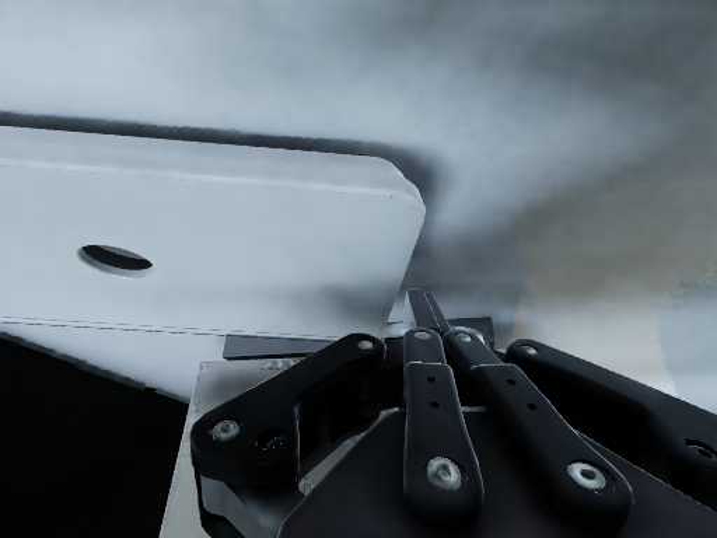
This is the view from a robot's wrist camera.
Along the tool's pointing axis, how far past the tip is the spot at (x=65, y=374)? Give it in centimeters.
10.1

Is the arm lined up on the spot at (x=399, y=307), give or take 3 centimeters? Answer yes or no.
yes

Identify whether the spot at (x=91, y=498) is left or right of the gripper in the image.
left

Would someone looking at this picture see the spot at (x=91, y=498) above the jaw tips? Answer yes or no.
no

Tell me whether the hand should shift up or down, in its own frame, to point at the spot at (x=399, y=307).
down

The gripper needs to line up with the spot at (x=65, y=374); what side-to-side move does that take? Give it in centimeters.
23.1 left

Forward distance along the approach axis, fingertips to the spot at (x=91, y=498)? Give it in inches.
3.2

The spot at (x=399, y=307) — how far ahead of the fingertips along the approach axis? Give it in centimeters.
2.8

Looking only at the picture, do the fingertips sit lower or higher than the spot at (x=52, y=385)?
higher

